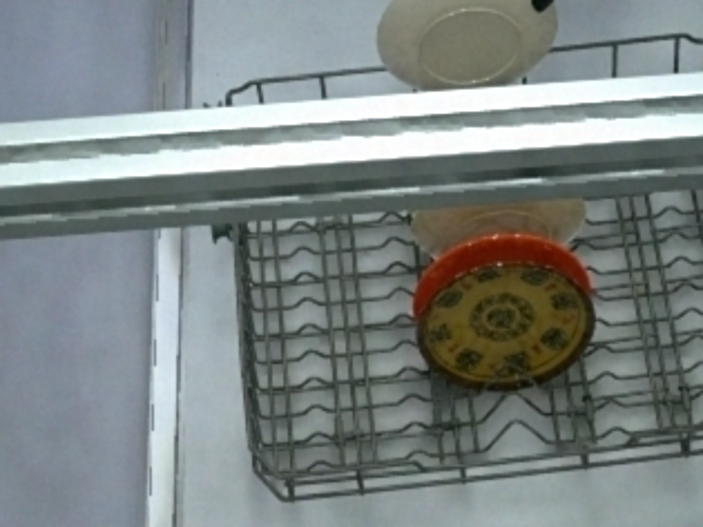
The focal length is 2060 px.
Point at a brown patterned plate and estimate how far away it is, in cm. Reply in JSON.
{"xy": [460, 329], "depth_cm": 175.2}
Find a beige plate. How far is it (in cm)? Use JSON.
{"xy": [443, 41], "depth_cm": 171.5}
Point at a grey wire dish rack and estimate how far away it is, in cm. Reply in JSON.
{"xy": [237, 235], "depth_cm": 178.0}
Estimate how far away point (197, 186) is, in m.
0.714
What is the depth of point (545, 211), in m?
1.760
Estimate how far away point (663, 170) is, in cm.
72.1
